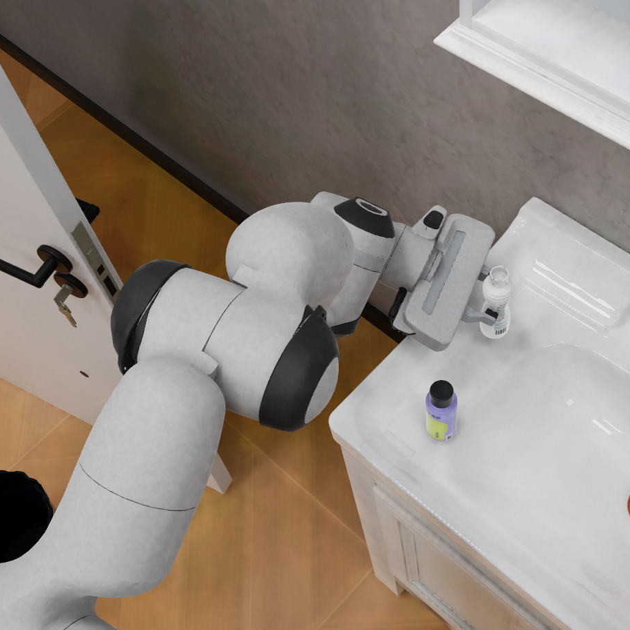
[INFO] the purple bottle at column 443, row 426 depth from viewpoint: 130 cm
[INFO] spatial distance the vanity cabinet at column 420, row 565 to the white bottle at column 496, row 285: 59 cm
[INFO] distance from camera to the white bottle at column 496, row 285: 126 cm
[INFO] the vanity cabinet at column 420, row 565 depth value: 162 cm
[INFO] measured distance the surface at column 412, row 472 to the purple bottle at column 443, row 426: 8 cm
[INFO] depth order the surface at column 502, row 10 vs the surface at column 180, row 626 - farther: the surface at column 180, row 626
[INFO] true distance the surface at column 502, row 10 to the surface at column 595, row 35: 11 cm
[INFO] nearest pick (the surface at column 257, row 562, the surface at column 478, row 551): the surface at column 478, row 551
